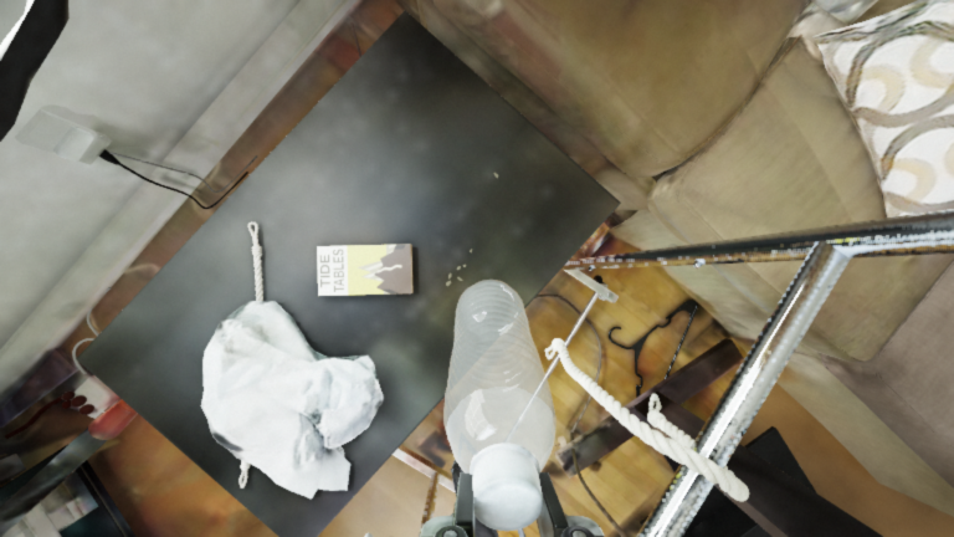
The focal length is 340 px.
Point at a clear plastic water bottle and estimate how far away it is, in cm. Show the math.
Position in the image: (482, 372)
Edge pixels: (448, 377), (545, 375)
Size in the image = sqrt((545 - 448)^2 + (377 - 375)^2) = 97 px
Physical size ≈ 5.6 cm
Depth = focal length * physical size / size in the image = 340 * 5.6 / 97 = 19.6 cm
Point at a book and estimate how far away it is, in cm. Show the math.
Position in the image: (337, 275)
Edge pixels: (318, 271), (412, 268)
Size in the image = sqrt((412 - 318)^2 + (271 - 268)^2) = 94 px
Physical size ≈ 17.2 cm
Depth = focal length * physical size / size in the image = 340 * 17.2 / 94 = 62.2 cm
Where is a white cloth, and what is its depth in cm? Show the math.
Position in the image: (270, 409)
Edge pixels: (204, 352), (353, 437)
Size in the image = sqrt((353 - 204)^2 + (437 - 352)^2) = 172 px
Physical size ≈ 29.2 cm
Depth = focal length * physical size / size in the image = 340 * 29.2 / 172 = 57.7 cm
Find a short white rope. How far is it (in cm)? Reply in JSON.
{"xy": [255, 251], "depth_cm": 63.4}
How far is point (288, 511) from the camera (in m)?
0.643
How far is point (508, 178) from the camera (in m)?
0.660
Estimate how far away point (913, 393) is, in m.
0.681
